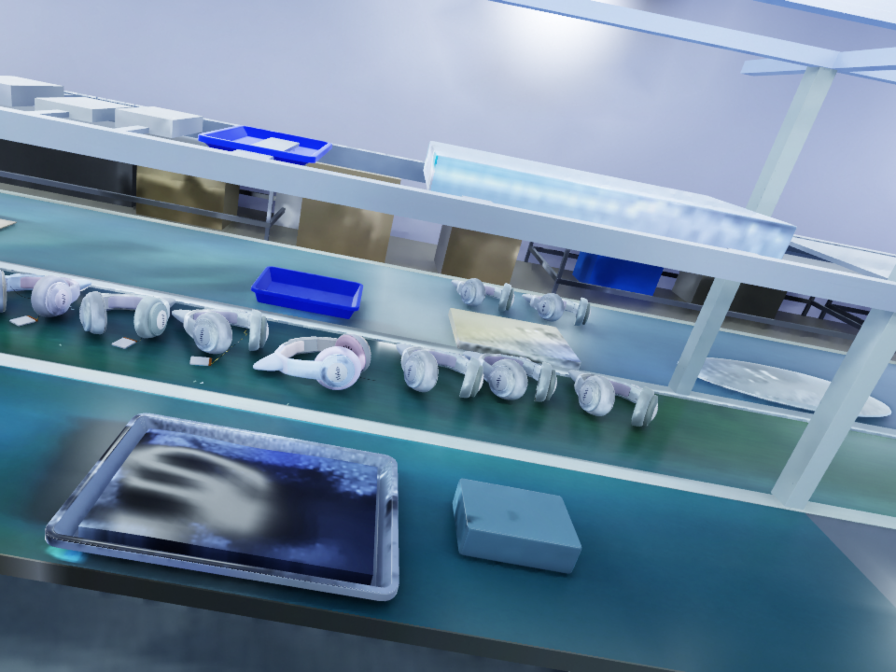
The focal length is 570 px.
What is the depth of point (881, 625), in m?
0.828
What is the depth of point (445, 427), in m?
1.116
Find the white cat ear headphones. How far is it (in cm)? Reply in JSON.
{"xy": [53, 295], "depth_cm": 119.4}
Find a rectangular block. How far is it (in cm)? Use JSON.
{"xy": [504, 522], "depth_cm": 80.6}
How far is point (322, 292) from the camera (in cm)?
166.6
